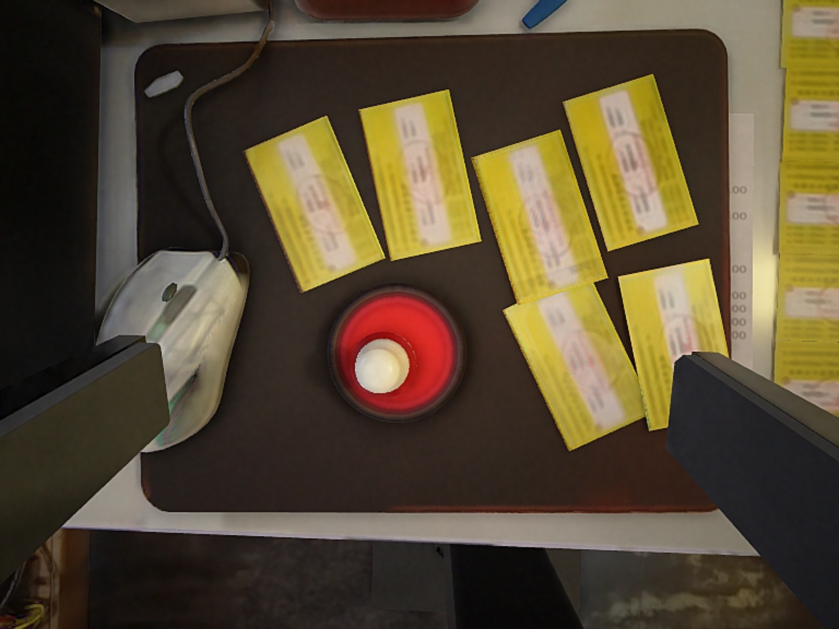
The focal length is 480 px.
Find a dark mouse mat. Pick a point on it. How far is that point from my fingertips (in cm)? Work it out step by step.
Where the fingertips would meet: pixel (416, 390), depth ≈ 7.6 cm
Dark mouse mat: pixel (272, 415), depth ≈ 28.2 cm
Ahead = object depth - fingertip depth = 28.2 - 7.6 = 20.6 cm
Right of the fingertips ≈ -8.6 cm
Down from the fingertips ≈ 4.8 cm
Straight-line distance = √(ahead² + right² + down²) = √(20.6² + (-8.6)² + 4.8²) = 22.8 cm
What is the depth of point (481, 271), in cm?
27.9
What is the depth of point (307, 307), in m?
0.282
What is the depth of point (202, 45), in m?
0.283
